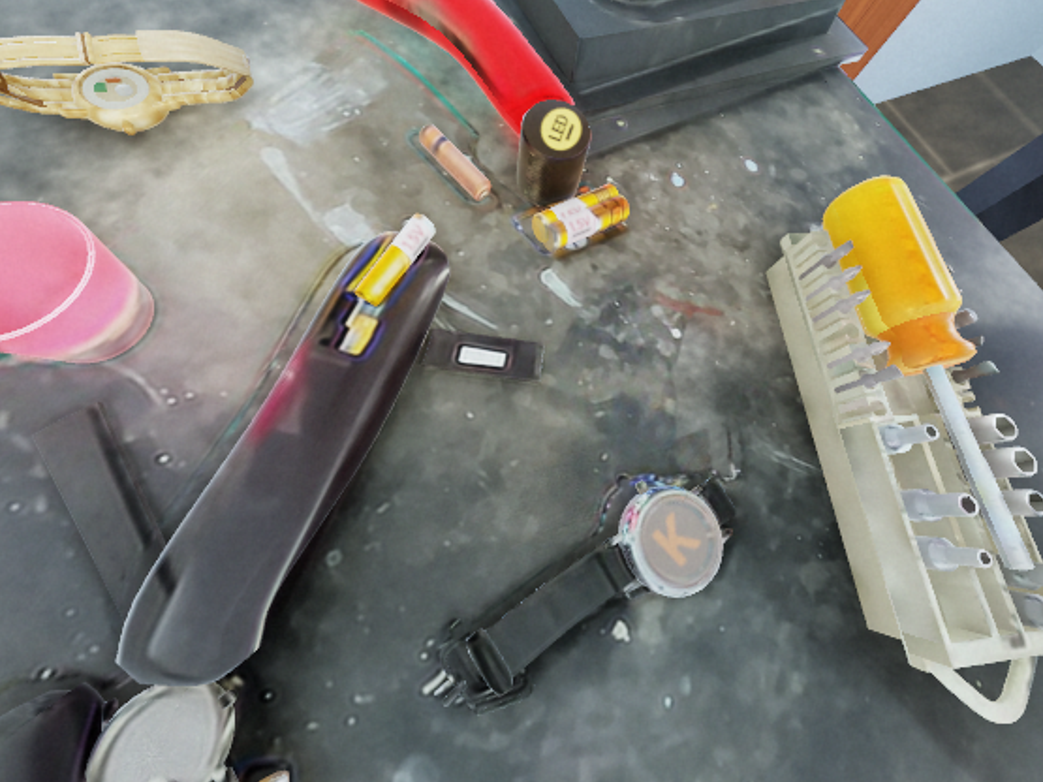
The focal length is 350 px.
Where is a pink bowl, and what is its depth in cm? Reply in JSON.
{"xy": [21, 307], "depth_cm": 14.5}
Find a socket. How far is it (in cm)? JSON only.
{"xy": [934, 508], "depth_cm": 13.1}
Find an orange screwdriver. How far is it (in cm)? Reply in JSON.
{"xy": [901, 294], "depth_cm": 14.6}
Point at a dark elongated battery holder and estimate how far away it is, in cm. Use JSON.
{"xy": [294, 461], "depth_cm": 12.4}
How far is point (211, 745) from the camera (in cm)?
10.7
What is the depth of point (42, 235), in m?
0.14
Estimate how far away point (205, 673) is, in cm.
10.6
